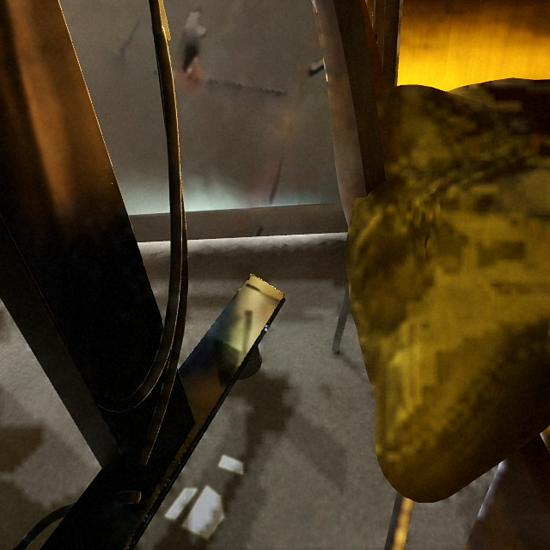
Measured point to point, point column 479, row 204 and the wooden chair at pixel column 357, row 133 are 68 mm apart.
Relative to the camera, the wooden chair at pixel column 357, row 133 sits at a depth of 192 mm.
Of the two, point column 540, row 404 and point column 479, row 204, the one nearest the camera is point column 540, row 404.
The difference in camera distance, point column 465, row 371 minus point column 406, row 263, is -40 mm.
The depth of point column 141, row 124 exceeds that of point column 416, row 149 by 836 mm.
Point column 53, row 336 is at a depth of 298 mm.
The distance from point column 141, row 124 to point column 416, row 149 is 1003 mm.
